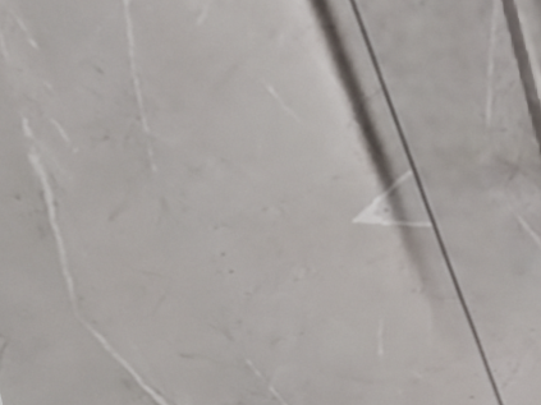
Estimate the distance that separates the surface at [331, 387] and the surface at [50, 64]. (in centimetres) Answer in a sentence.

Between the surface at [331, 387] and the surface at [50, 64], the distance is 21.6 cm.

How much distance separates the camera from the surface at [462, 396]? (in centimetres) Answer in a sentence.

From the viewpoint of this photo, the surface at [462, 396] is 73.0 cm away.

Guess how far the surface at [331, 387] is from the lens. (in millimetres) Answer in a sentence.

The distance from the camera to the surface at [331, 387] is 722 mm.

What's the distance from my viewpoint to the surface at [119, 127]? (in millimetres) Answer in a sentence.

Seen from the camera, the surface at [119, 127] lies at a depth of 636 mm.

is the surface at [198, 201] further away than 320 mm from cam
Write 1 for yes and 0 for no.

1

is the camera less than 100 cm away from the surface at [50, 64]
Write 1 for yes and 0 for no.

1

